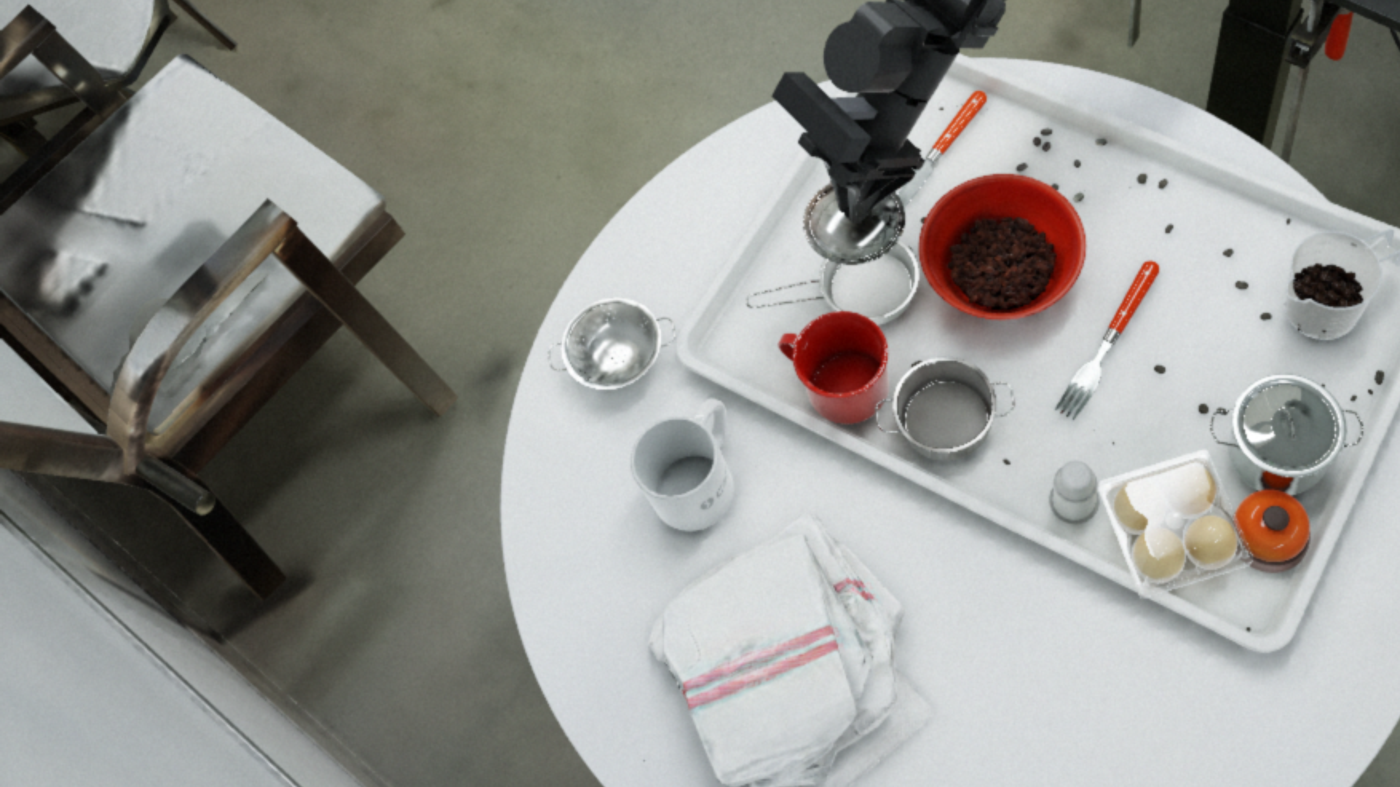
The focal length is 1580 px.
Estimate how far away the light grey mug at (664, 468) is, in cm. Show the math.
Real size ≈ 8.5 cm
Opposite edges: (632, 472), (724, 462)
Size in pixels = √((724 − 632)² + (472 − 462)²) = 93 px
Distance from the camera = focal length × real size / size in pixels = 1580 × 8.5 / 93 = 144.4 cm
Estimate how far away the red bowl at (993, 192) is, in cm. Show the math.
Real size ≈ 16.5 cm
Opposite edges: (918, 246), (1087, 246)
Size in pixels = 1087 − 918 = 169 px
Distance from the camera = focal length × real size / size in pixels = 1580 × 16.5 / 169 = 154.3 cm
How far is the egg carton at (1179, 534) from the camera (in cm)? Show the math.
Real size ≈ 11.5 cm
Opposite edges: (1155, 462), (1195, 582)
Size in pixels = √((1195 − 1155)² + (582 − 462)²) = 126 px
Distance from the camera = focal length × real size / size in pixels = 1580 × 11.5 / 126 = 144.2 cm
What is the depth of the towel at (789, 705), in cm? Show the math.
Real size ≈ 20.5 cm
Opposite edges: (726, 568), (824, 782)
Size in pixels = √((824 − 726)² + (782 − 568)²) = 235 px
Distance from the camera = focal length × real size / size in pixels = 1580 × 20.5 / 235 = 137.8 cm
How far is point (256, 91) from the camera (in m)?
2.752
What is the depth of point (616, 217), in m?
1.693
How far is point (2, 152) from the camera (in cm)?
276.3
